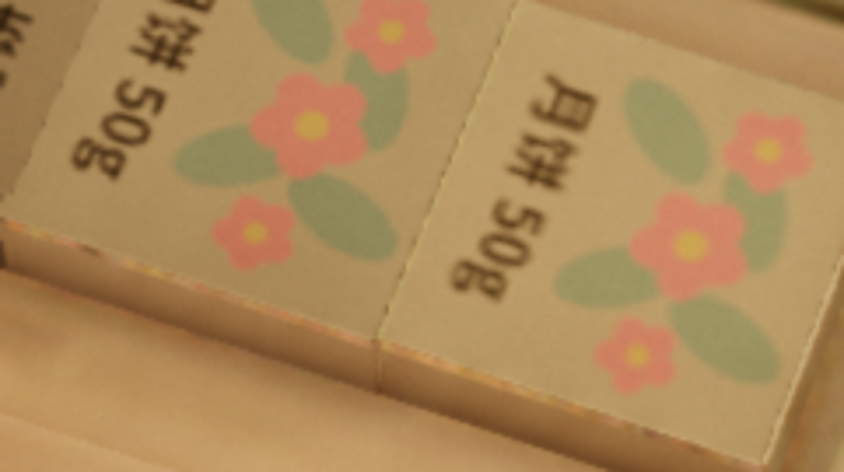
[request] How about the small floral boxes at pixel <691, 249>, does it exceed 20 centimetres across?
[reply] no
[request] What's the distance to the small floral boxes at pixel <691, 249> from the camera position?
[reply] approximately 126 centimetres
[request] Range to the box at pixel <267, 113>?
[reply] approximately 127 centimetres
